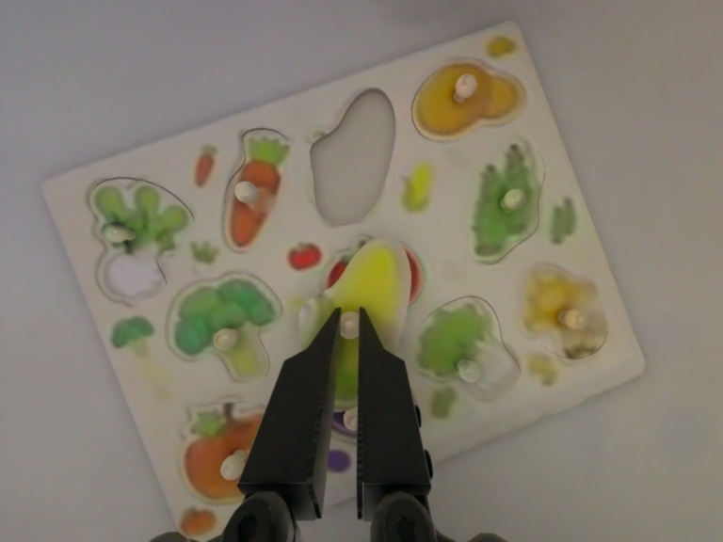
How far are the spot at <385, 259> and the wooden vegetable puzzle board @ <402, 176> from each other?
roughly 6.0 cm

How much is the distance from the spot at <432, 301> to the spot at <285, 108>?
My estimate is 14.4 cm.

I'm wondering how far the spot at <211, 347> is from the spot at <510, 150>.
About 21.4 cm.

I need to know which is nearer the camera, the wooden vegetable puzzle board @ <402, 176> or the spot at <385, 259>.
The spot at <385, 259> is closer to the camera.

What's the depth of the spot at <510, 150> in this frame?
Its depth is about 13.0 cm.

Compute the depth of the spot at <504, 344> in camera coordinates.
Close to 13.1 cm.

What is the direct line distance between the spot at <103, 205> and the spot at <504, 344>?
About 24.9 cm apart.

